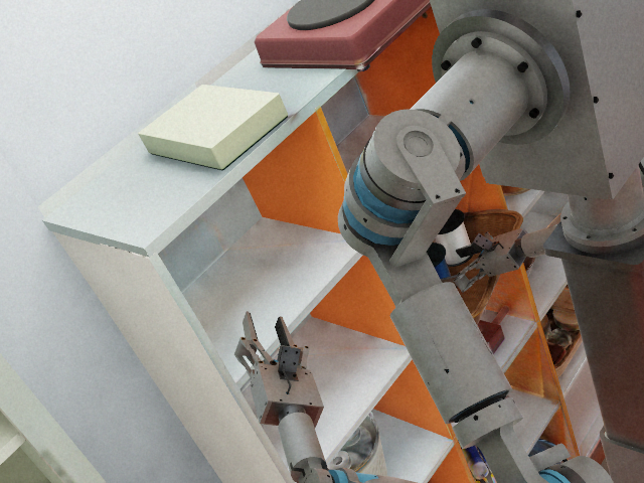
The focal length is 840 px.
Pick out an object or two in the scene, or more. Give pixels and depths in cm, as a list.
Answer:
- cream box [214, 137]: 133.8 cm

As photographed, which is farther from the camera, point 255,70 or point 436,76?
point 255,70

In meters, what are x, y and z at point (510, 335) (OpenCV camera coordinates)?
(0.473, 0.236, 2.110)

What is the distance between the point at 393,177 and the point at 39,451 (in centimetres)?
71.1

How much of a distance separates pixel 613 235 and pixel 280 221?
77.3 cm

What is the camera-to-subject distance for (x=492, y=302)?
217.7 cm

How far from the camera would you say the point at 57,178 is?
146.6 centimetres

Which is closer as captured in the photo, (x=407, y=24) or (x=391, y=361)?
(x=407, y=24)

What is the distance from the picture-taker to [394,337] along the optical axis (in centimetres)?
177.6

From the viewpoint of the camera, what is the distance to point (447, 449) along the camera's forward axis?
1.908 metres

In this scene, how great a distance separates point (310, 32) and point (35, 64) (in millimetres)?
475

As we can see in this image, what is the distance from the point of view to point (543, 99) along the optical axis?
0.907m

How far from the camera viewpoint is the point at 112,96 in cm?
151.6

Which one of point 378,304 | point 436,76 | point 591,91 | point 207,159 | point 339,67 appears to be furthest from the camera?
point 378,304

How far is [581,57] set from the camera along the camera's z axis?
900 millimetres

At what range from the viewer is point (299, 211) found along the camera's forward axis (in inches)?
66.46

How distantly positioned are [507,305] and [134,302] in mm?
1072

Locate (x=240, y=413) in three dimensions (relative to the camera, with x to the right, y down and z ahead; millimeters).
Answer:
(-138, 293, 1438)
